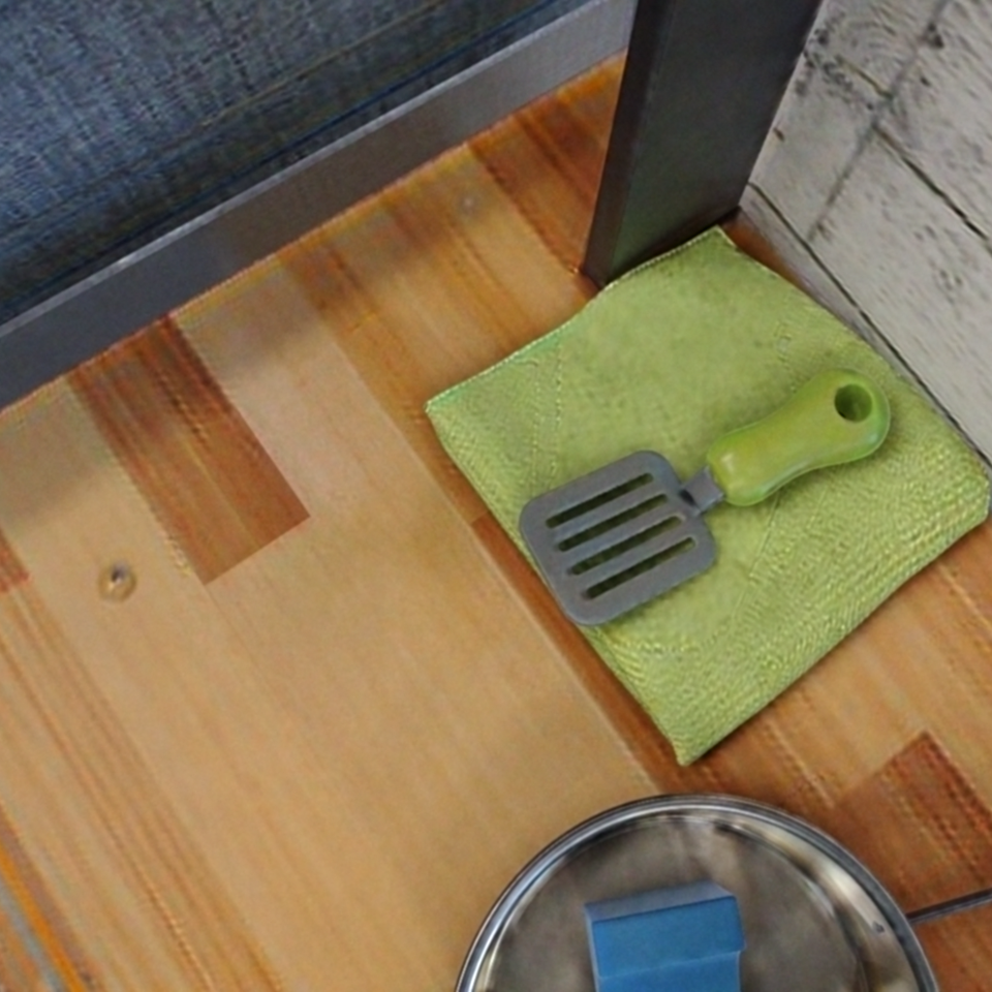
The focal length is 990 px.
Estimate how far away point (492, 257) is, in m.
0.266
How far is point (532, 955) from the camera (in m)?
0.221
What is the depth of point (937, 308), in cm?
22.6
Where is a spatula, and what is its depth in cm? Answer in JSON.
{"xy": [763, 464], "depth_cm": 23.0}
